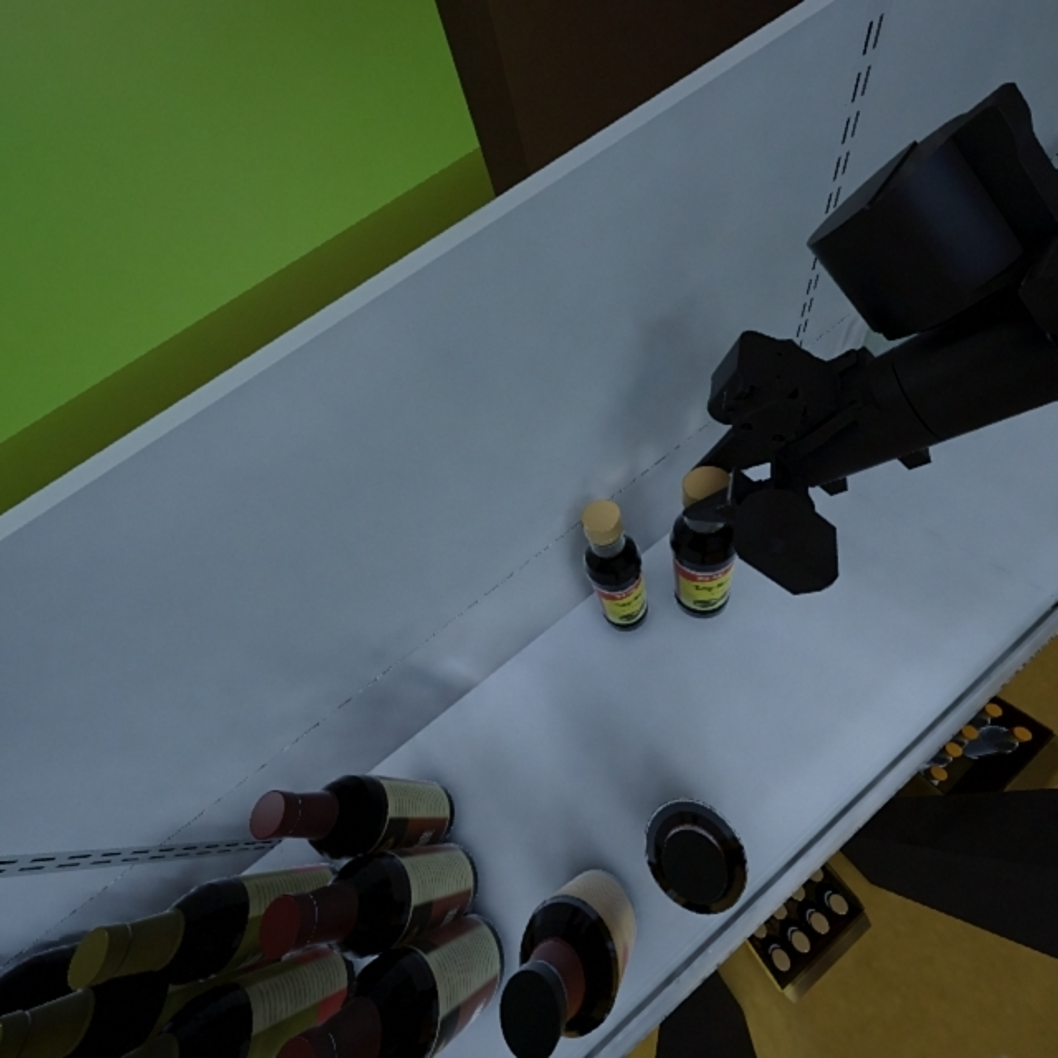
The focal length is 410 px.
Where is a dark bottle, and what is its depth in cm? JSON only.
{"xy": [695, 883], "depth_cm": 22.2}
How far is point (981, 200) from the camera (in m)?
0.15
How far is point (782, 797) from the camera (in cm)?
41.2
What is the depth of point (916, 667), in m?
0.44
